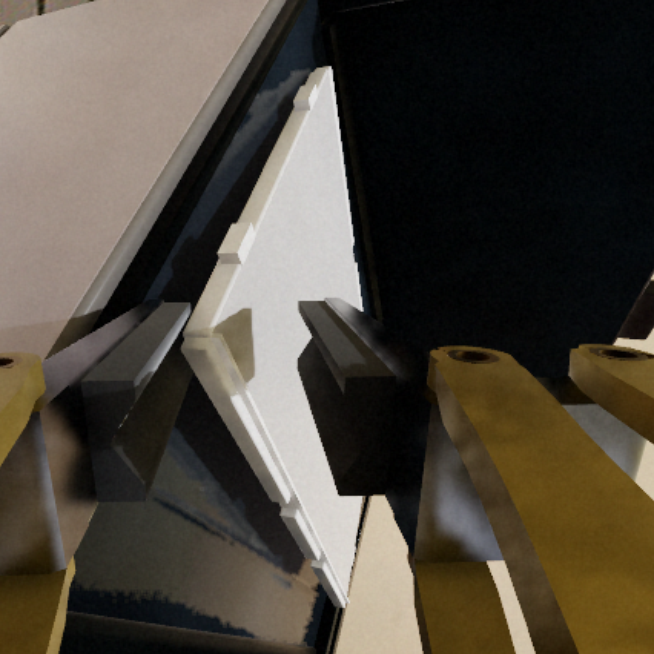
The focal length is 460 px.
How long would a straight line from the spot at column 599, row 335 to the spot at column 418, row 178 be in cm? 19.8
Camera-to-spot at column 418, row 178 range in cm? 31.5
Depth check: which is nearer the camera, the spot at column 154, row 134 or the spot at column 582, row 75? spot at column 154, row 134
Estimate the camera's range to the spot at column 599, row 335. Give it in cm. 39.2
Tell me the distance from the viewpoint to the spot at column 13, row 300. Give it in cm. 12.3
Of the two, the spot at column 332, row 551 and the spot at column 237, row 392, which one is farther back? spot at column 332, row 551
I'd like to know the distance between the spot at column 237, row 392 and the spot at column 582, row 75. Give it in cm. 22.8
